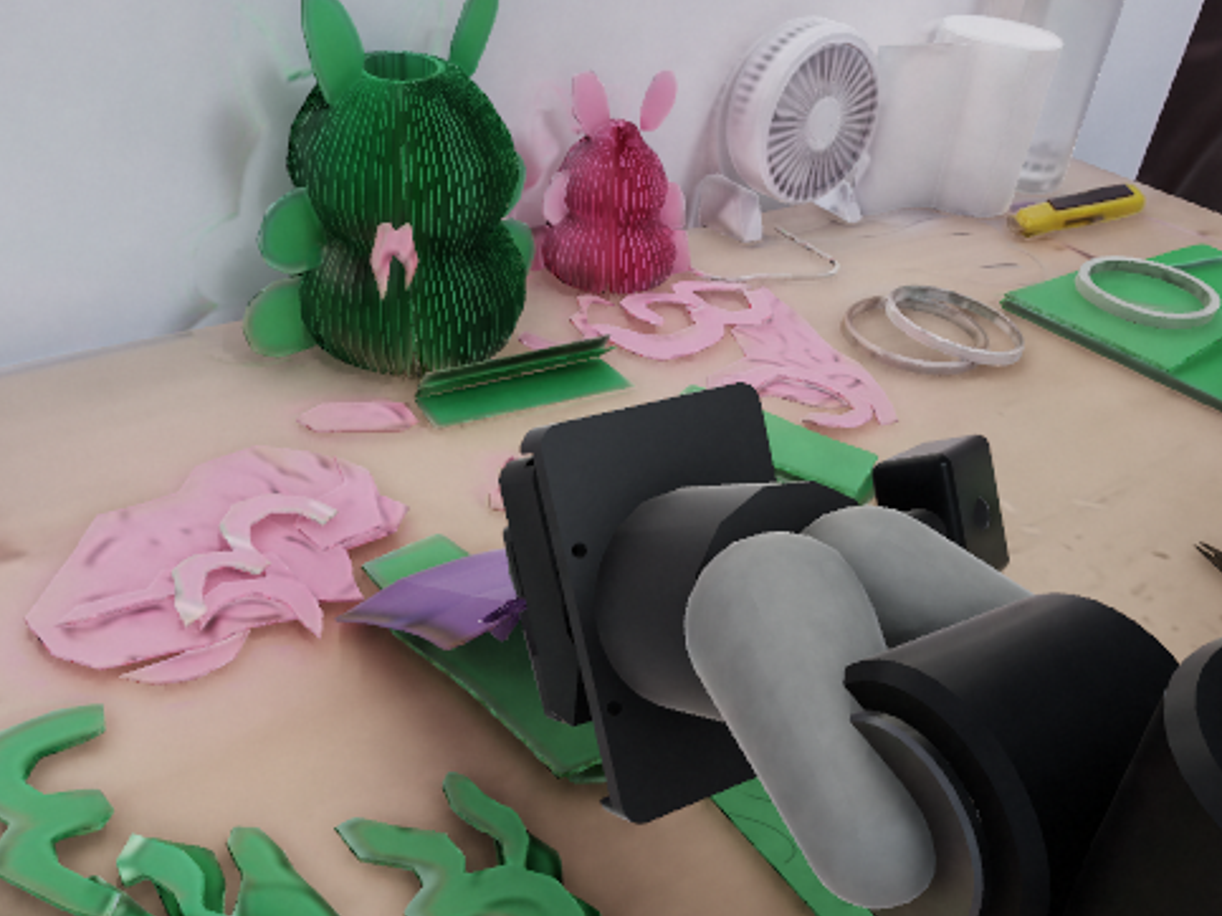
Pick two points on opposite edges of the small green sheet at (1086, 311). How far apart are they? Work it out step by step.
True size ≈ 12.2 cm
Edge pixels: (1007, 291), (1211, 344)
Size in the image = √((1211 - 1007)² + (344 - 291)²) = 211 px
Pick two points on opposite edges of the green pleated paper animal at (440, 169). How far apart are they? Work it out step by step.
True size ≈ 11.3 cm
Edge pixels: (288, 144), (523, 183)
Size in the image = √((523 - 288)² + (183 - 144)²) = 238 px
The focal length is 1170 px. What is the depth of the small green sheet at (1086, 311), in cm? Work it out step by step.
Depth = focal length × true size / size in the image = 1170 × 12.2 / 211 = 67.6 cm
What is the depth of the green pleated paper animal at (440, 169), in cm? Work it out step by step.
Depth = focal length × true size / size in the image = 1170 × 11.3 / 238 = 55.6 cm
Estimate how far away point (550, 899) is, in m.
0.34
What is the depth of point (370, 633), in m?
0.44
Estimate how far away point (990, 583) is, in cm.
23.6
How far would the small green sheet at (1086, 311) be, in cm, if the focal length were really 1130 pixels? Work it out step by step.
Depth = focal length × true size / size in the image = 1130 × 12.2 / 211 = 65.3 cm
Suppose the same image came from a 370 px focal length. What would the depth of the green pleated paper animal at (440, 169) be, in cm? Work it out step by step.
Depth = focal length × true size / size in the image = 370 × 11.3 / 238 = 17.6 cm
